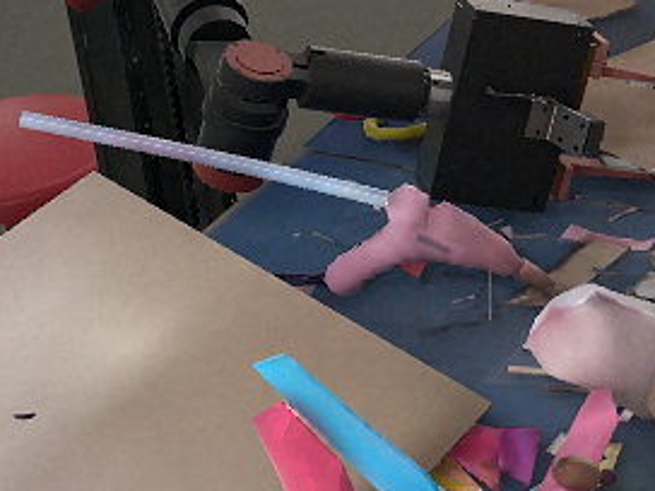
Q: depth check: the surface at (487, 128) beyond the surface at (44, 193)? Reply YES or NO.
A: NO
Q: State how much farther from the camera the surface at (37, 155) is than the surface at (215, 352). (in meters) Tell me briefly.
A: Around 1.267 meters deeper.
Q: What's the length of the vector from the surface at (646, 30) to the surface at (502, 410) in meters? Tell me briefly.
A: Close to 0.558 meters.
